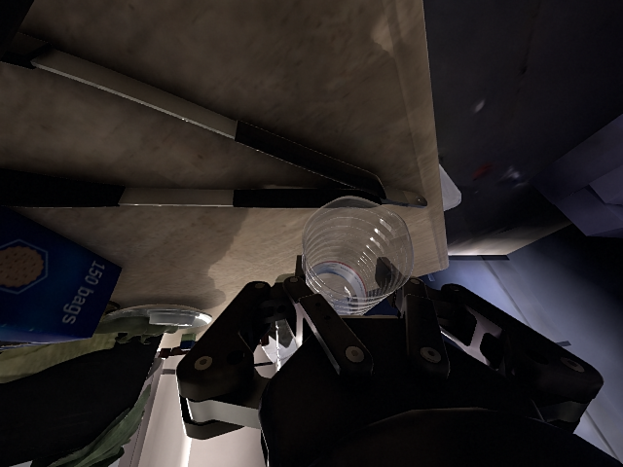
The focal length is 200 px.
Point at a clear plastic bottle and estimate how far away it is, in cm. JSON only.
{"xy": [371, 258], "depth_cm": 10.0}
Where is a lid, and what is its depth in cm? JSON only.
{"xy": [175, 319], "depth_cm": 35.3}
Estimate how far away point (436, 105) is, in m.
1.05
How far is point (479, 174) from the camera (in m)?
1.53
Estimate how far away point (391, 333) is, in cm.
8.3
